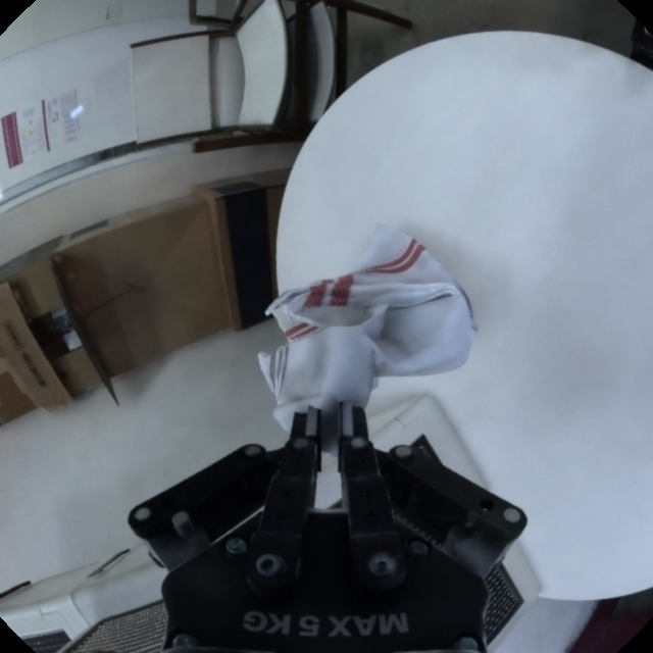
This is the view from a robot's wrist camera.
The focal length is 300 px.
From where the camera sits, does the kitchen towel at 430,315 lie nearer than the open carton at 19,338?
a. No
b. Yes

b

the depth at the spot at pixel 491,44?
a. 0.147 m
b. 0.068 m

a

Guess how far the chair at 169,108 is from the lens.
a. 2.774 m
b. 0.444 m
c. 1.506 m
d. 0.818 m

d

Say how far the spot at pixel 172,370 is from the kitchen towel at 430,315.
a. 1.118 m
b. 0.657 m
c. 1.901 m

a

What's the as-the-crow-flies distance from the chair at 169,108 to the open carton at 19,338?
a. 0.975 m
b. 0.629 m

a

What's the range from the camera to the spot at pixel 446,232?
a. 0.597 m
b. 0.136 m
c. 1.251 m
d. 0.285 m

d

